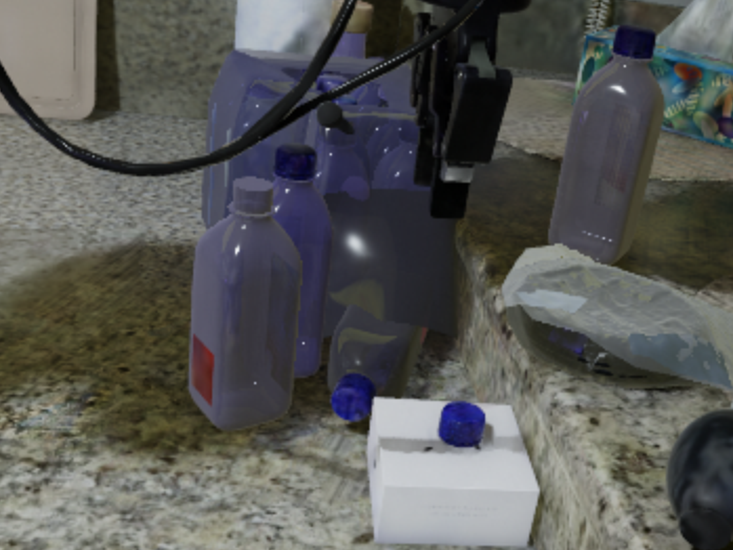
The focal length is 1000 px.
Q1. Point (124, 332) and point (116, 43): how much farther off is the second one in centimeters?
A1. 48.7 centimeters

Q2. Can you tell how much farther the camera is from point (89, 101) than from point (624, 475) in centimeters?
A2. 77.3 centimeters

Q3. How far away from the viewer does the translucent bottle at (620, 166) sit in centimeters?
A3. 73.5 centimeters

Q4. distance the translucent bottle at (620, 166) and point (124, 332)
[centimeters]
A4. 41.7 centimeters

Q5. How long would a straight line from point (89, 101) to point (116, 43) be in centimeters?
A5. 8.9 centimeters

Q6. How far from the camera would you say point (221, 38) is in centimeters?
A6. 133.1 centimeters

Q7. Checking: how far is point (471, 131) from my camera right now in centimeters?
A7. 54.4 centimeters

Q8. How far does the camera sit from point (448, 166) in centimeters?
A8. 57.4 centimeters

